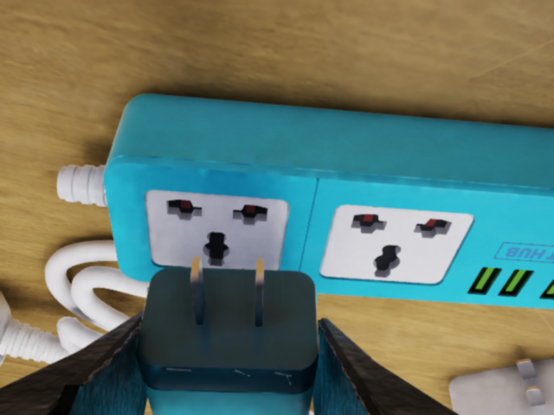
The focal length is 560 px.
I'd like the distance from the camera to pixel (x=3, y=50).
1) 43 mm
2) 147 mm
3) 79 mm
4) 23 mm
2
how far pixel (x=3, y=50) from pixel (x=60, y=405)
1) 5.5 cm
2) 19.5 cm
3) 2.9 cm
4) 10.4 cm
4
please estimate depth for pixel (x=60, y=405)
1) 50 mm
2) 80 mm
2
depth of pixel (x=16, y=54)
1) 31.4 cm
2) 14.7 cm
2
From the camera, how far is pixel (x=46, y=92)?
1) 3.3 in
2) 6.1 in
2
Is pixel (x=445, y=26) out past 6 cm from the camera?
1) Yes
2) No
1
